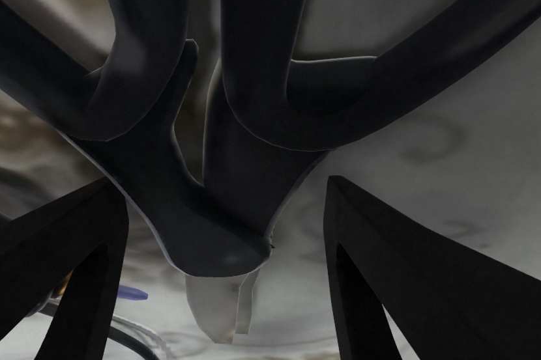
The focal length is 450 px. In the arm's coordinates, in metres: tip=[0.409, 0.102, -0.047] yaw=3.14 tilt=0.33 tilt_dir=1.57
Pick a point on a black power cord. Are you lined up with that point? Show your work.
Black power cord: at (112, 335)
Going straight down, the gripper lands at: (225, 186)
Error right in the picture ≈ -0.046 m
Error up in the picture ≈ -0.093 m
Picture right, in the arm's axes = (cos(yaw), sin(yaw)) = (cos(3.14), sin(3.14)) = (-1.000, 0.002)
Picture up, in the arm's axes = (-sin(yaw), cos(yaw)) = (-0.002, -1.000)
Move = error right × picture right + error up × picture up = -0.046 × (-1.000, 0.002) + (-0.093) × (-0.002, -1.000) = (0.046, 0.093) m
Goal = tip + move = (0.409, 0.102) + (0.046, 0.093) = (0.455, 0.195) m
Distance to move = √(0.046² + 0.093²) = 0.104 m
Lined up (within 0.02 m)? 0.104 ≥ 0.02, so no
